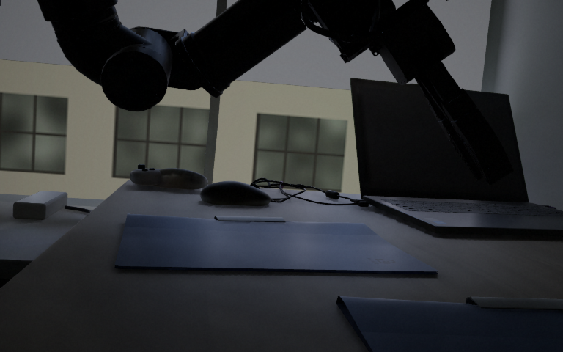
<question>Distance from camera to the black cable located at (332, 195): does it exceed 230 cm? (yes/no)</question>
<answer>no</answer>
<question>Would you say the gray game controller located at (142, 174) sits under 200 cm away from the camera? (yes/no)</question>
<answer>yes</answer>
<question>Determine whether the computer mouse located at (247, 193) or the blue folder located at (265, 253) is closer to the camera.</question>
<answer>blue folder</answer>
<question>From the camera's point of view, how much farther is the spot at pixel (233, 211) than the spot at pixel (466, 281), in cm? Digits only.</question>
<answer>29.1</answer>
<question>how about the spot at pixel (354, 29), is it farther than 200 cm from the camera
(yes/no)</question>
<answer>no</answer>
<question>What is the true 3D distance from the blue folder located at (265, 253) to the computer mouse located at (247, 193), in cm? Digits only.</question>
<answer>32.5</answer>
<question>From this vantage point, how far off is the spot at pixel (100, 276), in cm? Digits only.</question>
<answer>46.7</answer>
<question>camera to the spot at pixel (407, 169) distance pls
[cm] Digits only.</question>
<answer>105.3</answer>
